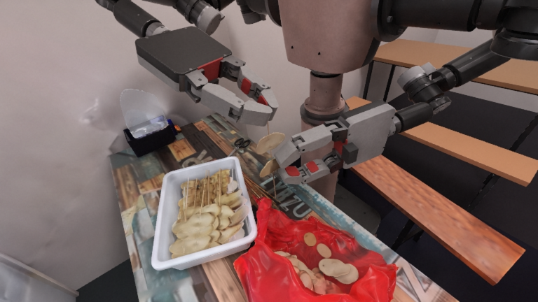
Of the red plastic bag at pixel [256, 275] and the filled skewer at pixel [192, 240], the one with the larger depth is the filled skewer.
The actual length of the container at pixel [152, 127] is close to twenty-eight centimetres.
Measured from the camera, the farther of the food slice at pixel [268, 140] and the container at pixel [152, 127] is the container.
